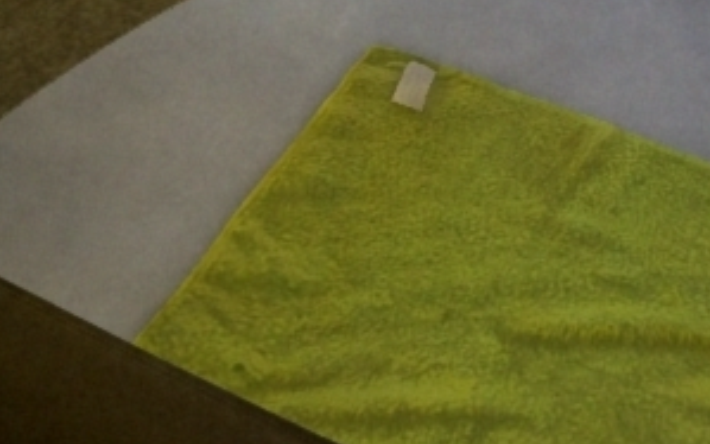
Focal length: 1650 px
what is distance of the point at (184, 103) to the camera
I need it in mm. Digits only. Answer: 970
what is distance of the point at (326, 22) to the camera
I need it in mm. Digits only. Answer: 1003
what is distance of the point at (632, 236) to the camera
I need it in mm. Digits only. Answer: 868
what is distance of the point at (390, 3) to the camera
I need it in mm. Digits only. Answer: 1008
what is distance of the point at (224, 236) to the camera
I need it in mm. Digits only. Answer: 894
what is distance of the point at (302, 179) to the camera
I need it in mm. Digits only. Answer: 912
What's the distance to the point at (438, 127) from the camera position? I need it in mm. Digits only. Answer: 930
